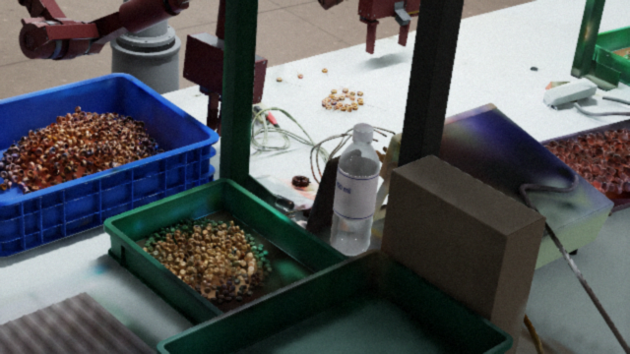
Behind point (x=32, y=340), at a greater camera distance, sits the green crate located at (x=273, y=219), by 0.27 meters.
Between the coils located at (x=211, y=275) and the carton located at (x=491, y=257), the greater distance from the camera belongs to the coils.
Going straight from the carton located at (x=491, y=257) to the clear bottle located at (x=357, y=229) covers 0.44 meters.
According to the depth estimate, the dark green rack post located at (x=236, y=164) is 1.83 meters from the camera.
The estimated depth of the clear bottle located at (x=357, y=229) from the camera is 1.70 meters.
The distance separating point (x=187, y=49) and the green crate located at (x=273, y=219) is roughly 0.41 meters.
